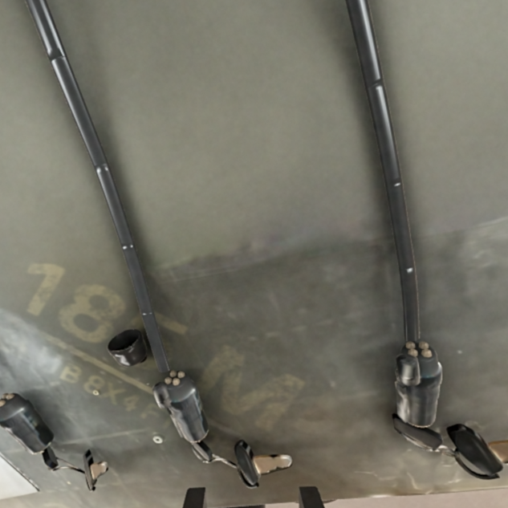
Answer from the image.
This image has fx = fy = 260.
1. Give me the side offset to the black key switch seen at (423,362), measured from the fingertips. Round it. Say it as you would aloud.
three inches to the right
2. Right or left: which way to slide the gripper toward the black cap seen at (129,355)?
left
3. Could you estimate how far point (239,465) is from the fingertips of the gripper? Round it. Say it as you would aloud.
three inches
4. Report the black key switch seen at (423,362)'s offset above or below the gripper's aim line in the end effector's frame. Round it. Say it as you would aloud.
two inches up
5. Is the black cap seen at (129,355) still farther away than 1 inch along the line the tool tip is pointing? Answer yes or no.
yes
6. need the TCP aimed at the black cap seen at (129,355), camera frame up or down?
up
